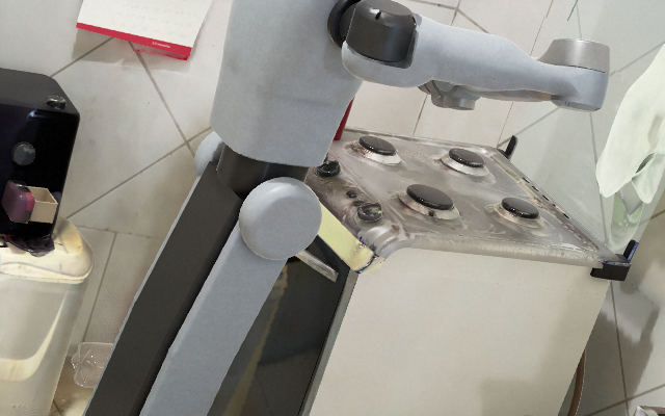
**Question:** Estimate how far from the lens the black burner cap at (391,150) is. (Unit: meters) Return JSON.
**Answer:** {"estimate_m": 3.83}

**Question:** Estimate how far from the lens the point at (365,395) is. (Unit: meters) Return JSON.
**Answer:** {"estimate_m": 3.63}

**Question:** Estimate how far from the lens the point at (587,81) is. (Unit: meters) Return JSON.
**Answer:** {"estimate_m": 3.14}

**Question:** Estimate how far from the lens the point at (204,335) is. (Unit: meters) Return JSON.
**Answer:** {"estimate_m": 3.35}

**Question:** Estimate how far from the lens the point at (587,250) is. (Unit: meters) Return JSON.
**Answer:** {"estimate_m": 3.75}

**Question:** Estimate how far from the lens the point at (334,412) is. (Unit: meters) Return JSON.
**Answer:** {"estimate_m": 3.62}

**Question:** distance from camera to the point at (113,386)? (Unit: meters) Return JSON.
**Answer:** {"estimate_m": 3.47}

